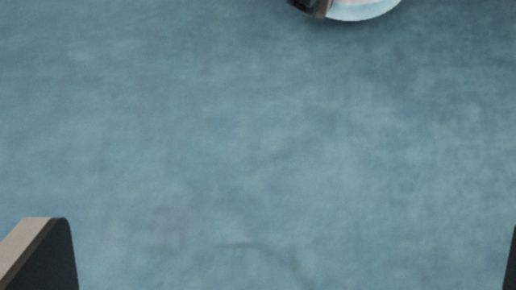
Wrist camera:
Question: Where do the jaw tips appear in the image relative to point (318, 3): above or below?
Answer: below

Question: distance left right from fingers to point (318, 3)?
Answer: 2 centimetres to the right

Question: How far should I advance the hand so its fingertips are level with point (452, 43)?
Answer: 17 centimetres

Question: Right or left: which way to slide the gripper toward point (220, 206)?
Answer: left

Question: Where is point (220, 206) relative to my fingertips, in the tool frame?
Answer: 2 centimetres to the left / 5 centimetres down / 12 centimetres forward

